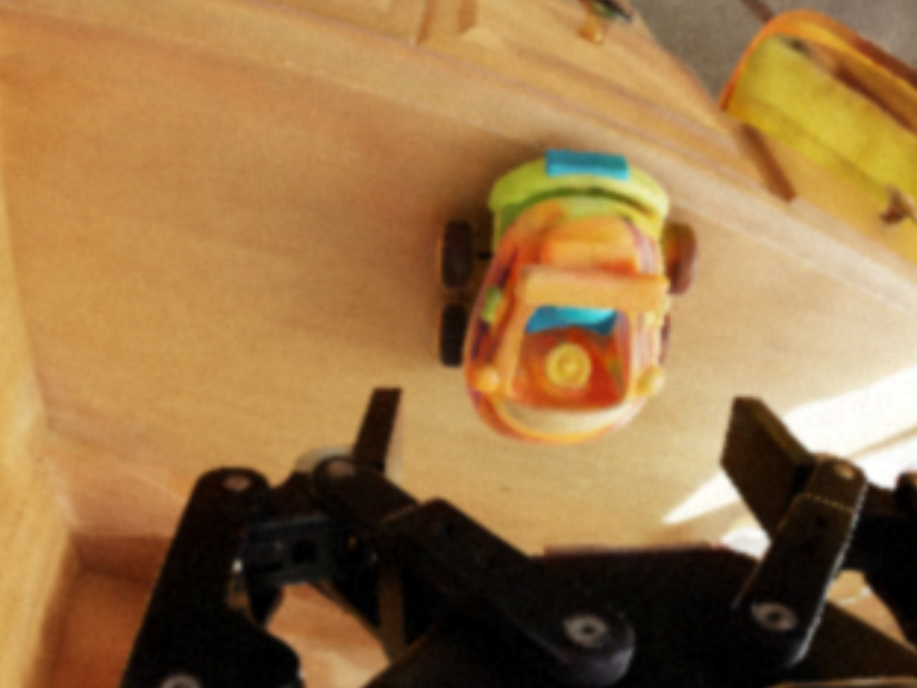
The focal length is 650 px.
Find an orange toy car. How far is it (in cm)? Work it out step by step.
Pixel: (568, 360)
Opposite edges: (563, 443), (571, 150)
Span in the image = sqrt((571 - 563)**2 + (443 - 150)**2) = 293 px
Actual span ~ 10.8 cm
Distance from the camera = focal length * actual span / span in the image = 650 * 10.8 / 293 = 24.0 cm
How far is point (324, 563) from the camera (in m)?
0.114
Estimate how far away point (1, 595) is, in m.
0.302
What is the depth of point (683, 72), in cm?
32.9
